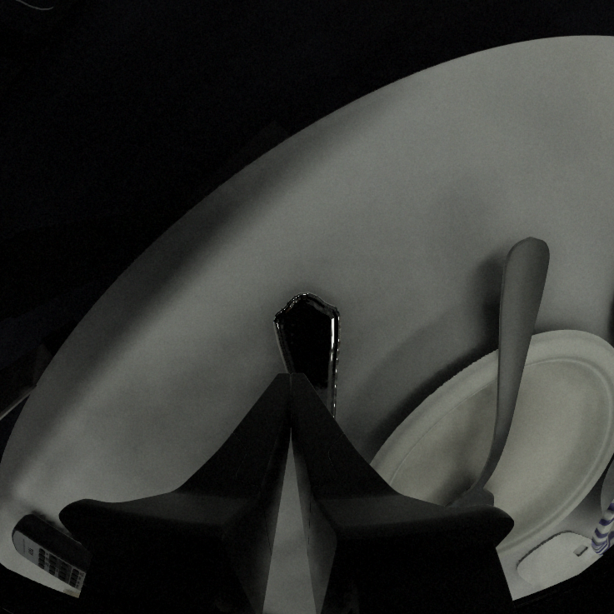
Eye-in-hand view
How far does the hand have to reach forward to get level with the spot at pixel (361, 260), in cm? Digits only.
1.8
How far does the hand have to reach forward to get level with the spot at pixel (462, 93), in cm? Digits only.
2.8
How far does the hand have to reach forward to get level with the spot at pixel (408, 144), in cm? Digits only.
2.5
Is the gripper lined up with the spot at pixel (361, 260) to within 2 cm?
No
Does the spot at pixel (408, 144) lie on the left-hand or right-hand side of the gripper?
right
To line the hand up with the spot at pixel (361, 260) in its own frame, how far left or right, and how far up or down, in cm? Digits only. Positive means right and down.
[2.3, -3.7]
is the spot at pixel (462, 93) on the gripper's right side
Yes
